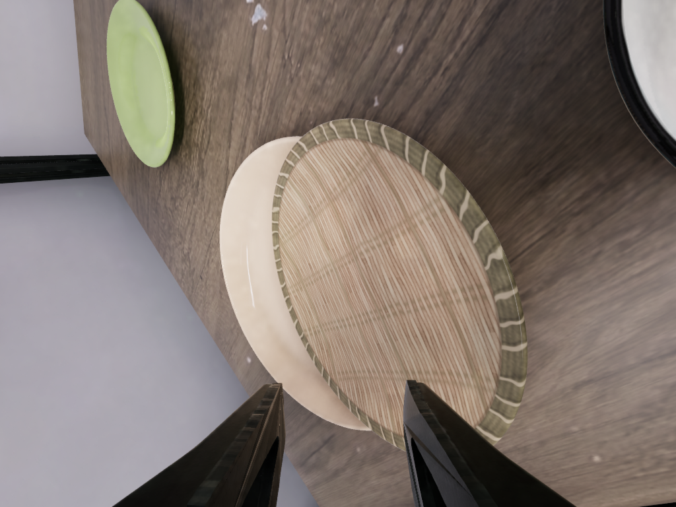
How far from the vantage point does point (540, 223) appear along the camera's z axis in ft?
0.44

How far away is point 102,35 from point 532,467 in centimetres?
59.0

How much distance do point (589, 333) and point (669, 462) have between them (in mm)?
59

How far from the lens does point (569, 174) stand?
0.407 feet

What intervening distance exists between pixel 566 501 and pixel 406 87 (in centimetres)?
16.4

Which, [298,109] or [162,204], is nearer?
[298,109]

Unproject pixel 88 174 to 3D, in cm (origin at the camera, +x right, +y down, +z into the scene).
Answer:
(-45.4, -14.3, 56.7)

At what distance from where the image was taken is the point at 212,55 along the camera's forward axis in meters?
0.25

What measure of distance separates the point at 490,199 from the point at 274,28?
17.4 cm

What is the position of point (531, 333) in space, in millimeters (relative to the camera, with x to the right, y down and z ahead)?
(93, 38, 149)

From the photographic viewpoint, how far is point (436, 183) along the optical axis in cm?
11.2

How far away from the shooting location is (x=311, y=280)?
219 millimetres

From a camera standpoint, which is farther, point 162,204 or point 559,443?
point 162,204

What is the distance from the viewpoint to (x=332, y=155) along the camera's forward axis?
157 mm

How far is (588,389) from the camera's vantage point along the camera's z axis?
140 millimetres

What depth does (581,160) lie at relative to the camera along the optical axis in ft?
0.40

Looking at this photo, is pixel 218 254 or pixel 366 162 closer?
pixel 366 162

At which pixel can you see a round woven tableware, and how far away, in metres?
(361, 239), 0.163 metres
